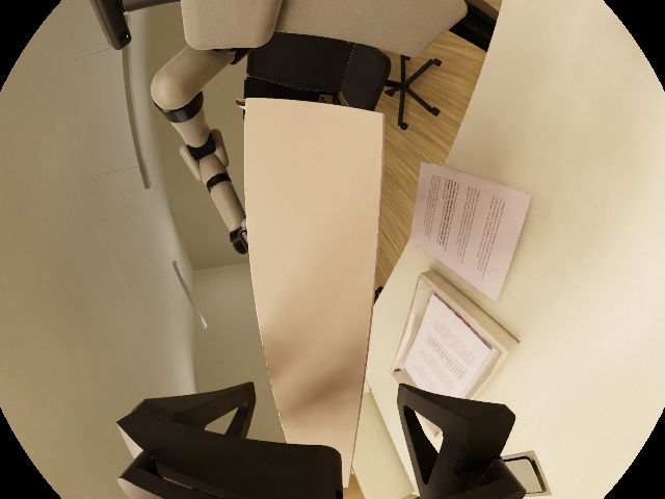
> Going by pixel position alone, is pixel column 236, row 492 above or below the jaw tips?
Below.
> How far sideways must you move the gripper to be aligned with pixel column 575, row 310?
Right by 378 mm.
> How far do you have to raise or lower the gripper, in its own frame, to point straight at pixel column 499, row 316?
Down by 55 mm.
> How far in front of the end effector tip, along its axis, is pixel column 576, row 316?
122 mm.
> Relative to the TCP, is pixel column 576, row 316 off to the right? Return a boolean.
True
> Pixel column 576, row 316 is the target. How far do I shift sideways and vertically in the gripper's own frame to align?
Right by 380 mm and down by 24 mm.
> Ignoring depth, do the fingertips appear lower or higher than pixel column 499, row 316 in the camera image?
Lower.
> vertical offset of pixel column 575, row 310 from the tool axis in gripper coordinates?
Down by 14 mm.
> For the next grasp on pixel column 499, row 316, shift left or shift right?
Right.
